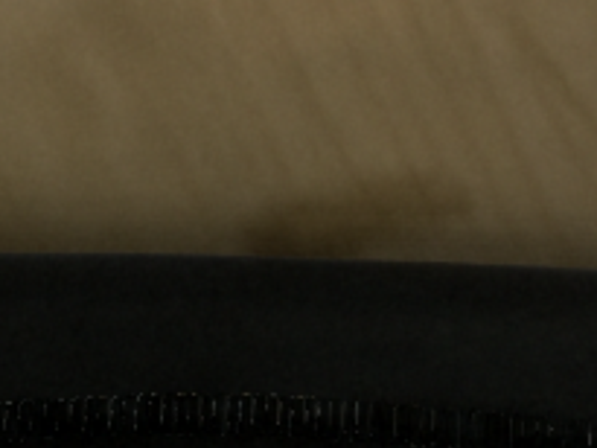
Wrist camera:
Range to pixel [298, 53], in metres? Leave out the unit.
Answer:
0.180
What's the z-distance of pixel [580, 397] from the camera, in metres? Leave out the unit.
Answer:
0.154
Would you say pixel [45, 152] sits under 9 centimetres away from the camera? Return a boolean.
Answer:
false
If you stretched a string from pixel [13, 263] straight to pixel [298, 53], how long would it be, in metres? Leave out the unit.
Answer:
0.041
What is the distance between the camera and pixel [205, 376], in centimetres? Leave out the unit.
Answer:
15.8
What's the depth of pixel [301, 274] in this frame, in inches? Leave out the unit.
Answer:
6.5
